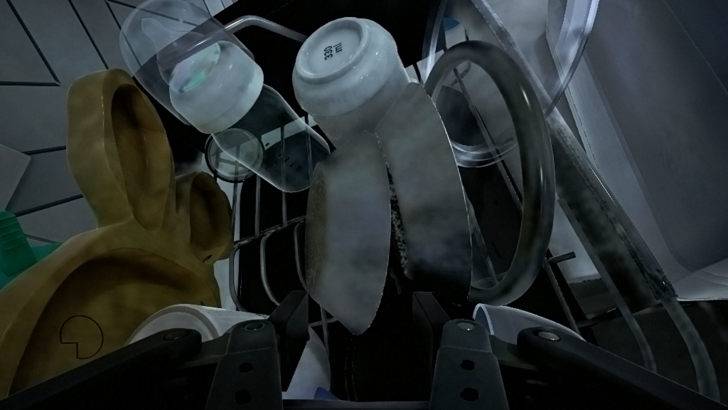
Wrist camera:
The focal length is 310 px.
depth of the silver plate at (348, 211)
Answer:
About 0.159 metres
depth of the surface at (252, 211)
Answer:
About 0.384 metres
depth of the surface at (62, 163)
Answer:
About 0.285 metres
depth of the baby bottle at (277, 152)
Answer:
About 0.237 metres
